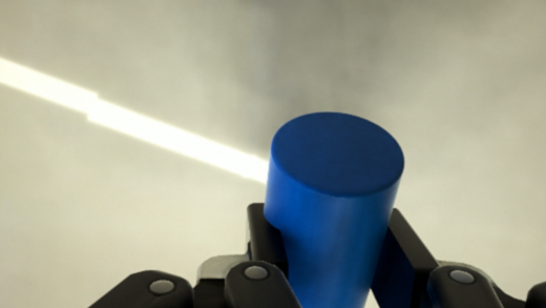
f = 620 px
The distance from the camera to point [3, 168] minus the distance to point [7, 32] comes out to 3 cm.
From the viewpoint of this photo, point [141, 302] is 11 cm away.
Point [512, 65] sits 19 cm from the camera.
Relative to the camera, point [415, 226] sits at a depth of 23 cm.
Point [129, 254] has a depth from the camera of 23 cm.
